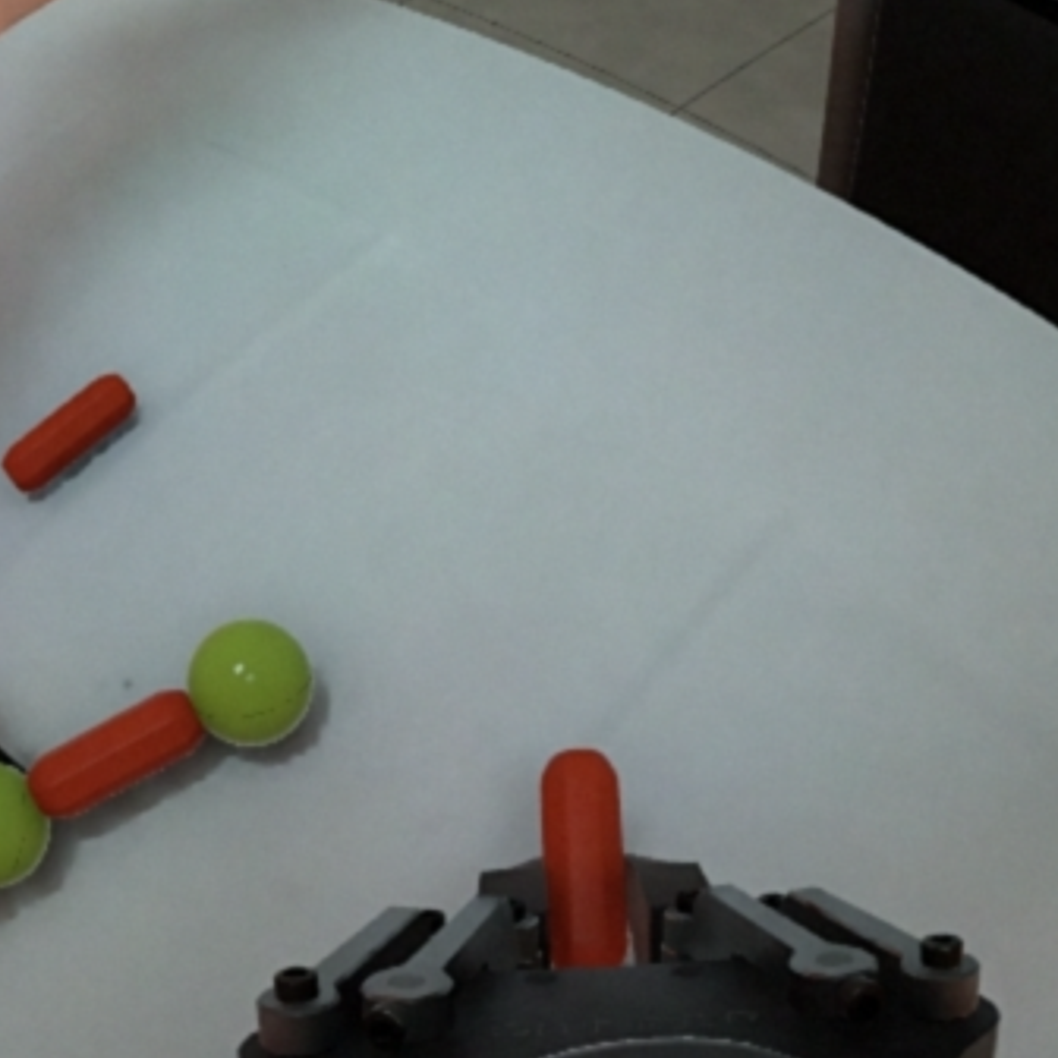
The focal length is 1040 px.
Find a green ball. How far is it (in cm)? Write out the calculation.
Location: (228, 672)
Edge pixels: (205, 636), (295, 727)
Size in the image = sqrt((295 - 205)**2 + (727 - 636)**2) = 128 px
Actual size ~ 3.4 cm
Depth = focal length * actual size / size in the image = 1040 * 3.4 / 128 = 27.6 cm
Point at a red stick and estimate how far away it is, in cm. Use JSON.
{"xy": [146, 732], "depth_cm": 25.8}
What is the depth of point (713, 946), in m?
0.148
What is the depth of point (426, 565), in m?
0.308
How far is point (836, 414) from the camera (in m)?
0.331
